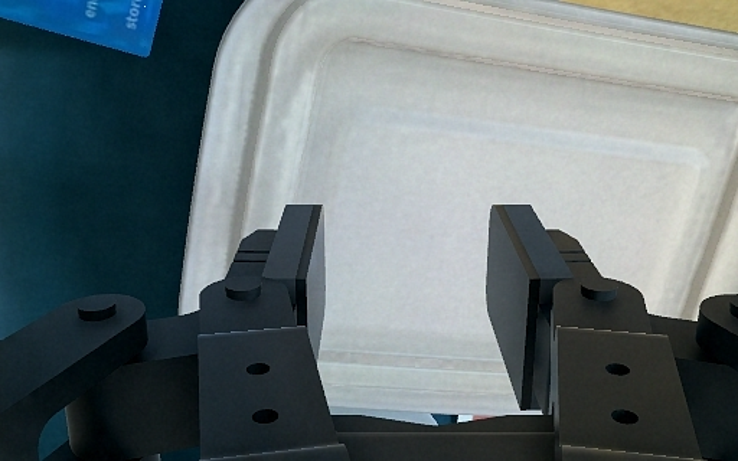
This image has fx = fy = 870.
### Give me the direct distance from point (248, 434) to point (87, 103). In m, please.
My estimate is 0.213 m.

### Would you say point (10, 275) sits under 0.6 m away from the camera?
yes

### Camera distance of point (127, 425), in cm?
It's 11.3 cm away.

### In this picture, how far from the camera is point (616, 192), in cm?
The camera is 25.6 cm from point (616, 192).

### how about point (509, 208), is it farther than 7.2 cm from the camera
yes

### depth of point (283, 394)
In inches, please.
Around 3.3 in.

